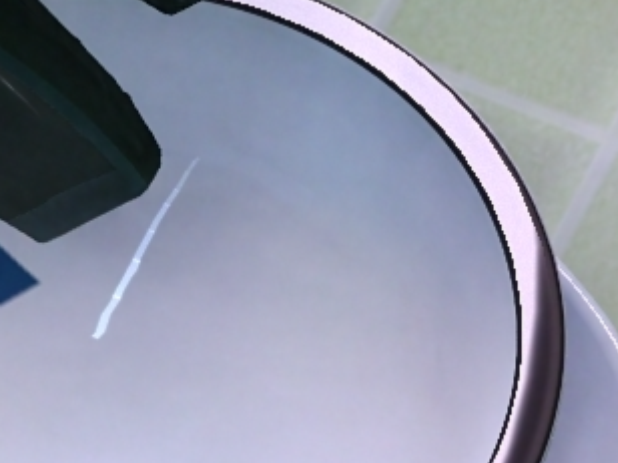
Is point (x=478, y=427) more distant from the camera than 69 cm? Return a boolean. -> false
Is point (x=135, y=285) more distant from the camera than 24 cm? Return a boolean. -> true
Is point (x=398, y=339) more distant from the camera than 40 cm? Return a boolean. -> true
